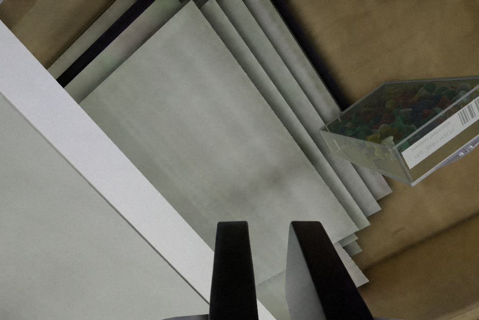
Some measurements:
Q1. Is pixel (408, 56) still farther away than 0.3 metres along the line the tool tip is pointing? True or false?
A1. false

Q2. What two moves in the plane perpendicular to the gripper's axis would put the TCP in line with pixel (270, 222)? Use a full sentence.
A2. Aligning the claw with pixel (270, 222) in the end effector's frame takes 0.03 metres to the right and 0.10 metres down.

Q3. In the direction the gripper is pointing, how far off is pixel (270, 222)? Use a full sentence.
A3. The gripper's remaining advance to be level with pixel (270, 222) is 0.18 metres.

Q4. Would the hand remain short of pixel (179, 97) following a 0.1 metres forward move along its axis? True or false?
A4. true

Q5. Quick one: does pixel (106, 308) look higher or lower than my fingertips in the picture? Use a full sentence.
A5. In the picture, pixel (106, 308) appears lower than the fingertips.

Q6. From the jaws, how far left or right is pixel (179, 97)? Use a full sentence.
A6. Laterally, pixel (179, 97) lies away from the gripper tips by 0.05 metres to the left.

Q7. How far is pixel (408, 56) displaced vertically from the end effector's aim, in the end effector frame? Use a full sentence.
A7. According to the wrist camera, pixel (408, 56) sits relative to the claw's center line at 0.04 metres up.

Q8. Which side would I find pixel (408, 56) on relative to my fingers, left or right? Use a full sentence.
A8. To center on pixel (408, 56), the arm must translate right.

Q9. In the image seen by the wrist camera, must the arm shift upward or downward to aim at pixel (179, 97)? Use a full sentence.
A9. For the fingers to point right at pixel (179, 97), the wrist-cam view says move up.

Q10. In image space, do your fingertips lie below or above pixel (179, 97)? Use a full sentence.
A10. The fingertips appear below pixel (179, 97) in the shot.

